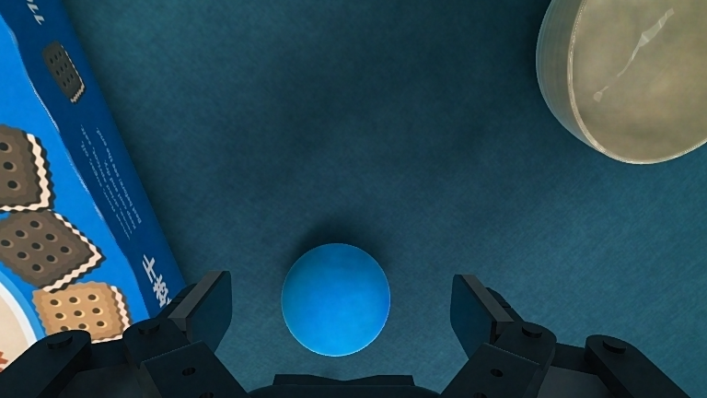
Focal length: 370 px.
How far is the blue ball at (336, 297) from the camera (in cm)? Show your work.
Real span ≈ 6.0 cm
Endpoints: (336, 243), (336, 356)
Apparent span = 356 − 243 = 113 px
Depth = focal length × real span / apparent span = 370 × 6.0 / 113 = 19.6 cm
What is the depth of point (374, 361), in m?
0.284
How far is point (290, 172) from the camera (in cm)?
21.9
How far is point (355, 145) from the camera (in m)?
0.220
